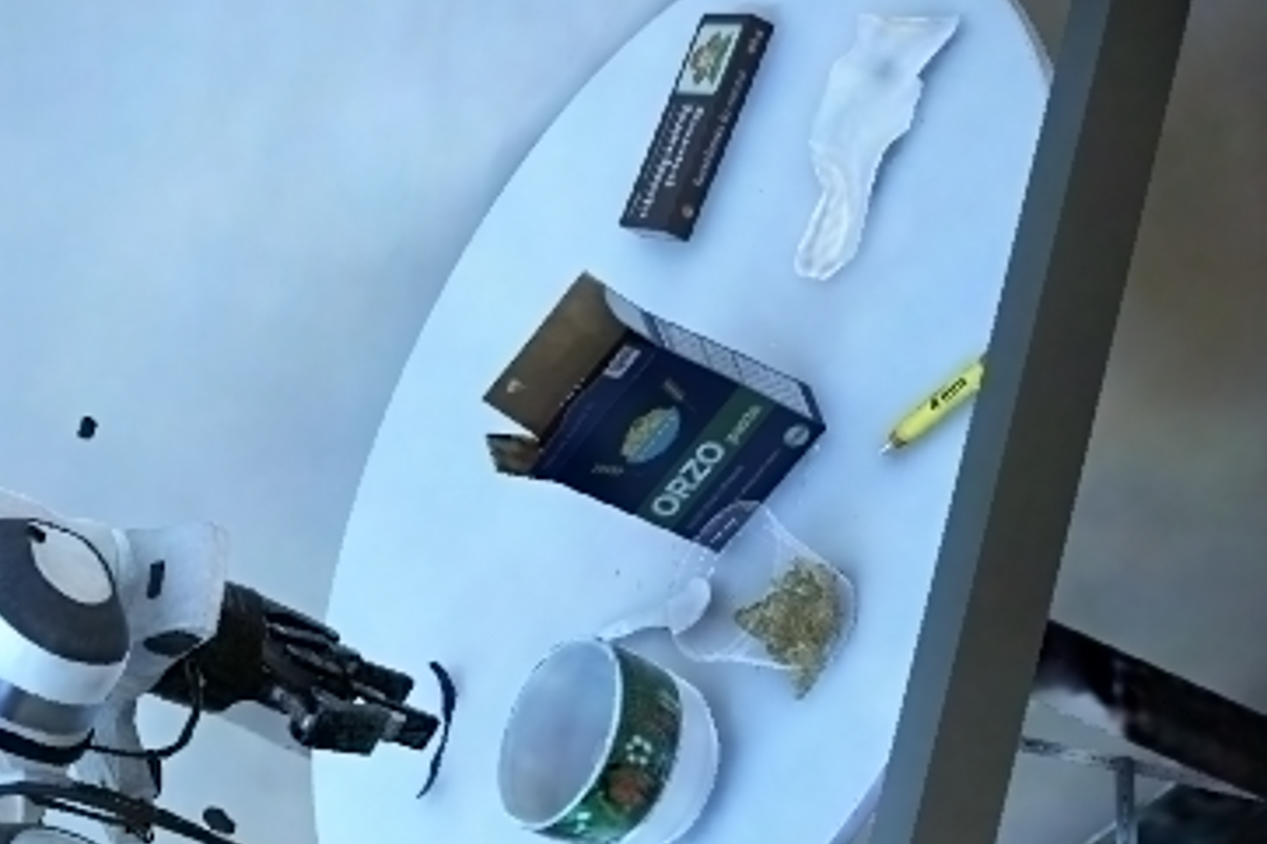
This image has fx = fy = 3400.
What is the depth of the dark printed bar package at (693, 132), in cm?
223.8
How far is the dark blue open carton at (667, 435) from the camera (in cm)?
205.9
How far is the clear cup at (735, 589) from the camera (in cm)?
199.3
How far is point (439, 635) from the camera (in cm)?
232.9
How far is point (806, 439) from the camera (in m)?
2.02
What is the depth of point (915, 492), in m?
1.92
